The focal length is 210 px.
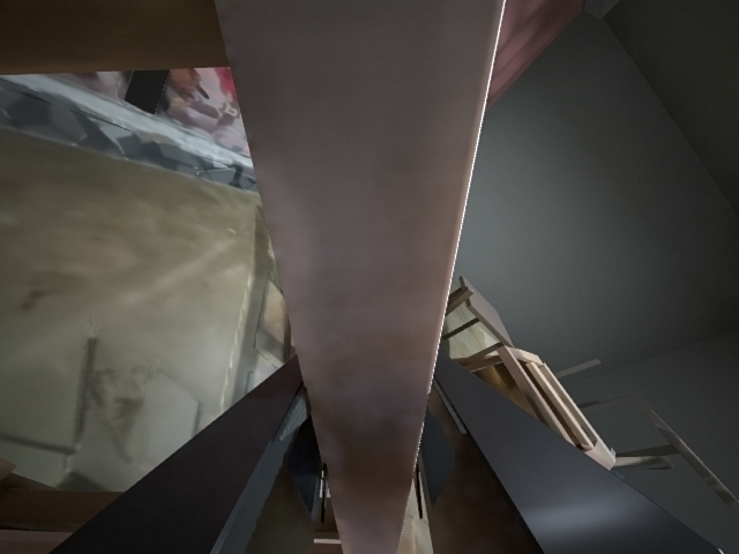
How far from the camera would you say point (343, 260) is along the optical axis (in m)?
0.035

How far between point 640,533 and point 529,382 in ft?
3.377

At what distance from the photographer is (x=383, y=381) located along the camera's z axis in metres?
0.048

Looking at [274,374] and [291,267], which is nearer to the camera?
[291,267]

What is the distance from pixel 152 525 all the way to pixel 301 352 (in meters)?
0.027

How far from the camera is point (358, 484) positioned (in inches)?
2.92

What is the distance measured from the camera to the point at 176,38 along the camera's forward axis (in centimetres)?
3.1

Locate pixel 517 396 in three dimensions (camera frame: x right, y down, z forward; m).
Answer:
(0.700, 0.564, 1.009)

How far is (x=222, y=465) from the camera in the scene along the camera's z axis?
0.111 feet

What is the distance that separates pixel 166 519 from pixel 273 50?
5.8cm

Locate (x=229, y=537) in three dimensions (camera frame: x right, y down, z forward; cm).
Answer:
(-1.7, 3.2, 2.7)

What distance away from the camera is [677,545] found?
0.079 ft

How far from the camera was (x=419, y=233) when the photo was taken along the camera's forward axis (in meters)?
0.032

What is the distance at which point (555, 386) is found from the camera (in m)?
1.031

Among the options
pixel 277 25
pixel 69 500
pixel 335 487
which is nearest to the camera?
pixel 277 25

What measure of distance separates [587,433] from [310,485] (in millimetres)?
1399

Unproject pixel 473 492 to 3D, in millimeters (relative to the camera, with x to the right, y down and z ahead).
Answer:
(18, 38, 37)

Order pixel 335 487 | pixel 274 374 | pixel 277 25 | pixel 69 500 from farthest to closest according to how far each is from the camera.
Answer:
1. pixel 69 500
2. pixel 335 487
3. pixel 274 374
4. pixel 277 25

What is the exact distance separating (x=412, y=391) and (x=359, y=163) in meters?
0.048

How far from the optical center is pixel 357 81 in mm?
24

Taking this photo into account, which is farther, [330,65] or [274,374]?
[274,374]

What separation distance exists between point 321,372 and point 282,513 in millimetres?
26

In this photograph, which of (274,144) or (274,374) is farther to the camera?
(274,374)
